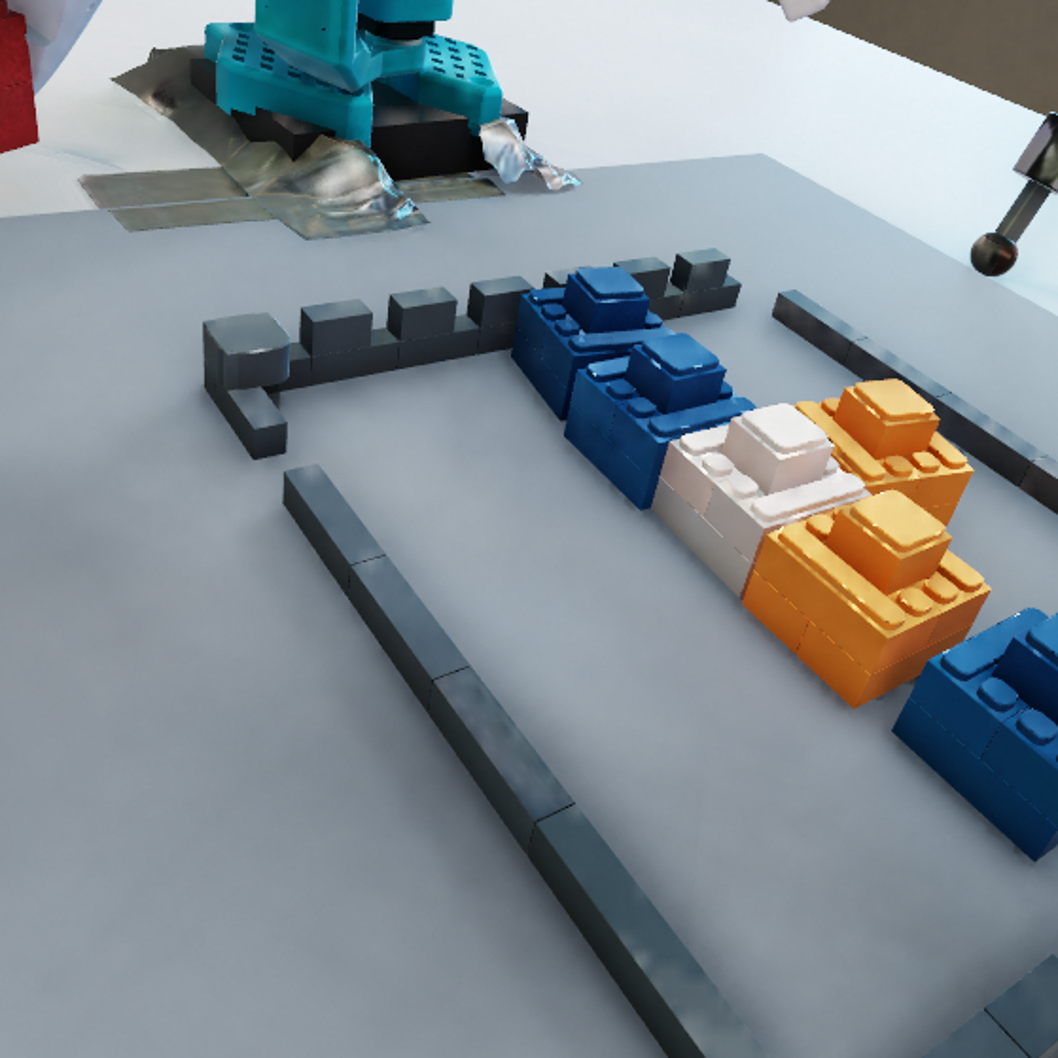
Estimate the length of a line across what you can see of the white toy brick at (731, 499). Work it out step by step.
True span ≈ 3.8 cm
Opposite edges: (681, 539), (821, 428)
Span in pixels = √((821 - 681)² + (539 - 428)²) = 179 px
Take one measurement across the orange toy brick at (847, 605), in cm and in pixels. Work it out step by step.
True span ≈ 3.7 cm
Opposite edges: (798, 658), (931, 517)
Span in pixels = √((931 - 798)² + (658 - 517)²) = 194 px
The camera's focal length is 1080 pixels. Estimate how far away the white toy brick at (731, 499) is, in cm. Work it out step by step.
Depth = focal length · true span / span in pixels = 1080 · 3.8 / 179 = 22.9 cm
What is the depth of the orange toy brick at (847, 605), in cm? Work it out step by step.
Depth = focal length · true span / span in pixels = 1080 · 3.7 / 194 = 20.6 cm
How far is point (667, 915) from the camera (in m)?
0.165
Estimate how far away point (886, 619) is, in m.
0.196
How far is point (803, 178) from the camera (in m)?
0.459
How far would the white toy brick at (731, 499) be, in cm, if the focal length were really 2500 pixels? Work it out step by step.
Depth = focal length · true span / span in pixels = 2500 · 3.8 / 179 = 53.1 cm
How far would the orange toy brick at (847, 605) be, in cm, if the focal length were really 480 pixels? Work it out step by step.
Depth = focal length · true span / span in pixels = 480 · 3.7 / 194 = 9.2 cm
